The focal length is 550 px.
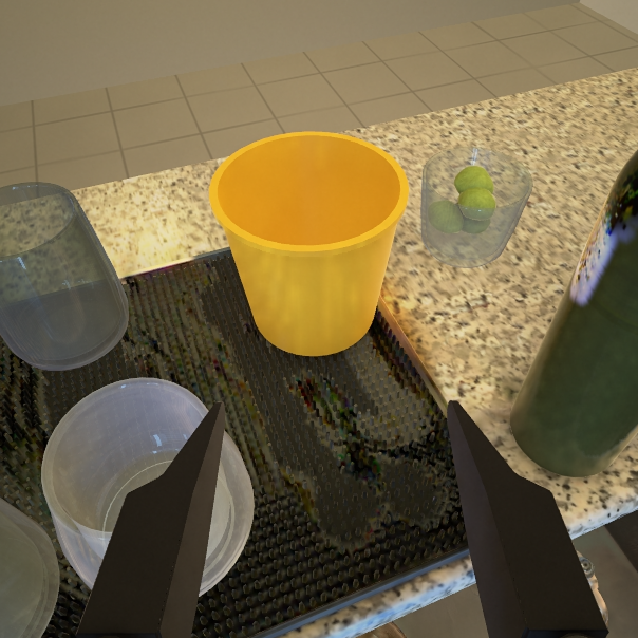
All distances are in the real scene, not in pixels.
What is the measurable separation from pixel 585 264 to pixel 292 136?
21.0 centimetres

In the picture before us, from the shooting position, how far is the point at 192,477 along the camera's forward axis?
108 millimetres

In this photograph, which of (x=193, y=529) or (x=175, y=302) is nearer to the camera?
(x=193, y=529)

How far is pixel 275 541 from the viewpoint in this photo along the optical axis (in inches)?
12.65

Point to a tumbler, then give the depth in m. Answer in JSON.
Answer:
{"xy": [56, 295], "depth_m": 0.339}

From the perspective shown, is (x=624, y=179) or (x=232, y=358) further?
(x=232, y=358)

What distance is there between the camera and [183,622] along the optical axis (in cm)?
9.7

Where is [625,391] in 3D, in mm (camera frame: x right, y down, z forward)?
(151, 35, 270)

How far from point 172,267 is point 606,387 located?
334 millimetres

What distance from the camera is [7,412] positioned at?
0.375m

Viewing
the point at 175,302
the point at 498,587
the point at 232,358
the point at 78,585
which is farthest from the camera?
the point at 175,302

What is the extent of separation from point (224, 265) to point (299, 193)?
0.106m

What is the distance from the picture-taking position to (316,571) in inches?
11.89

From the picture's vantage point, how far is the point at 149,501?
0.103 meters

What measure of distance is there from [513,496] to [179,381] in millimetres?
314

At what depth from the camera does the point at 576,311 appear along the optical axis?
0.876 ft

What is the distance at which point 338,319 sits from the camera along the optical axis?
362 mm

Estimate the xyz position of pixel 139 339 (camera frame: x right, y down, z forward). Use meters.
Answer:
(-0.134, 0.015, 0.415)
